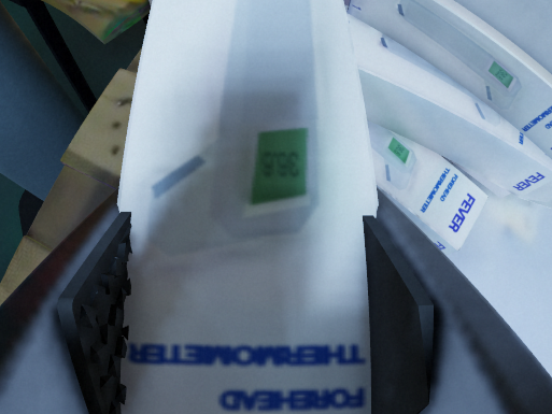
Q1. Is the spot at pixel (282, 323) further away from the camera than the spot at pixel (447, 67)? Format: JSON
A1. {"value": false}

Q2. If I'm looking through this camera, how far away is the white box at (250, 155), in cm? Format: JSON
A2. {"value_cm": 7.2}

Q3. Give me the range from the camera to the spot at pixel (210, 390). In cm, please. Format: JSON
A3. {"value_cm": 5.7}

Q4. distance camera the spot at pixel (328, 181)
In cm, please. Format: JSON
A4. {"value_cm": 7.1}

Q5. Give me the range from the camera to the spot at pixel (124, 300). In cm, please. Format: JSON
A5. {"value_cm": 5.9}

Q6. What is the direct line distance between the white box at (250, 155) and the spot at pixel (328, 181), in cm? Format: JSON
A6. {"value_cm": 1.4}

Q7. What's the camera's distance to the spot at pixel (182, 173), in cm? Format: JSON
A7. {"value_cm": 7.0}

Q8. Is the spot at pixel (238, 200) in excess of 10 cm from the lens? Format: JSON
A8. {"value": false}

